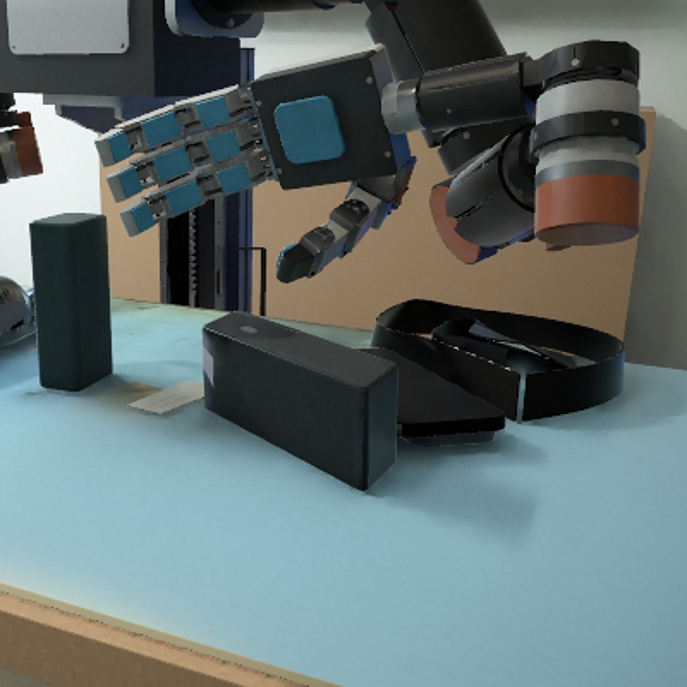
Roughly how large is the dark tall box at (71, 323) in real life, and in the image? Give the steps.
Physical span ≈ 12.4 cm
Edges: (67, 213), (75, 391)
Span in pixels = √((75 - 67)² + (391 - 213)²) = 178 px
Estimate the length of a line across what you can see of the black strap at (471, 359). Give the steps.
Physical span ≈ 18.3 cm
Edges: (369, 343), (624, 385)
Span in pixels = √((624 - 369)² + (385 - 343)²) = 258 px
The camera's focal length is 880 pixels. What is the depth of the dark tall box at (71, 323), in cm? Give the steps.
Distance = focal length · physical span / span in pixels = 880 · 12.4 / 178 = 61.3 cm
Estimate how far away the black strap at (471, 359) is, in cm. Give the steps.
Distance = focal length · physical span / span in pixels = 880 · 18.3 / 258 = 62.4 cm
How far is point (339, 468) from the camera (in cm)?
48.9
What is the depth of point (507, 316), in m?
0.716
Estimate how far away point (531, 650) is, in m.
0.351
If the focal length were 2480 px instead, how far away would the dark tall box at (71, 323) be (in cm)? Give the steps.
Distance = focal length · physical span / span in pixels = 2480 · 12.4 / 178 = 172.8 cm
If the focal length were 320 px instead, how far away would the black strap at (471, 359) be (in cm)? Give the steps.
Distance = focal length · physical span / span in pixels = 320 · 18.3 / 258 = 22.7 cm
